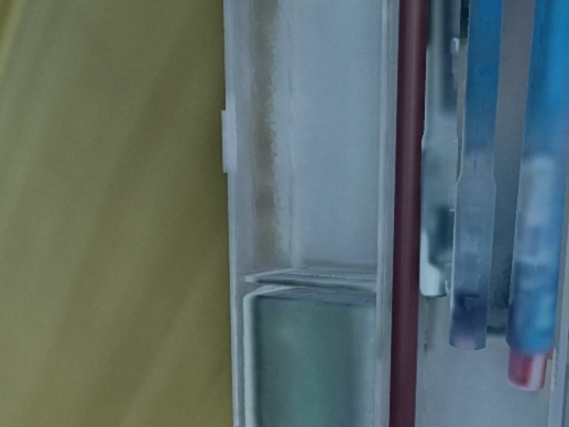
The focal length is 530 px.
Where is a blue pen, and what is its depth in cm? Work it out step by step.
Location: (531, 252)
Edges: (521, 155), (567, 159)
Span in pixels = √((567 - 521)² + (159 - 155)²) = 46 px
True span ≈ 1.0 cm
Distance from the camera = focal length · true span / span in pixels = 530 · 1.0 / 46 = 11.5 cm
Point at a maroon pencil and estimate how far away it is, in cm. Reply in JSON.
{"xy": [409, 205], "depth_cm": 13.8}
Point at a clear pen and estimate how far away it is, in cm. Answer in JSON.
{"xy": [439, 18], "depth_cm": 12.8}
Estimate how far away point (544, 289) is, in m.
0.128
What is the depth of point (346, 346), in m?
0.141
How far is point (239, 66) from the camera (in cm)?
14.1
